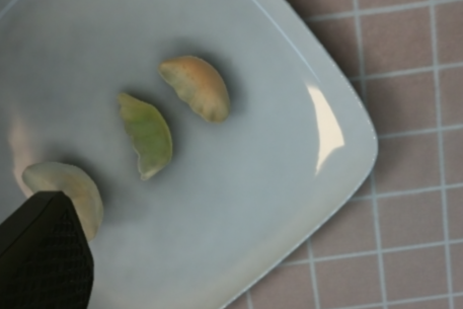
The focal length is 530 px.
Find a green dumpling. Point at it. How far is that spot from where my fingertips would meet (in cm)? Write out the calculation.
Where the fingertips would meet: at (337, 229), depth ≈ 10.1 cm
Green dumpling: at (140, 125), depth ≈ 32.0 cm
Forward = object depth − fingertip depth = 32.0 − 10.1 = 21.9 cm
Right of the fingertips ≈ -10.5 cm
Down from the fingertips ≈ -5.0 cm
Distance = √(forward² + right² + down²) = √(21.9² + (-10.5)² + (-5.0)²) = 24.8 cm
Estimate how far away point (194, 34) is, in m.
0.329
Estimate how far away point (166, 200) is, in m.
0.352
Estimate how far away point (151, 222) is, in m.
0.356
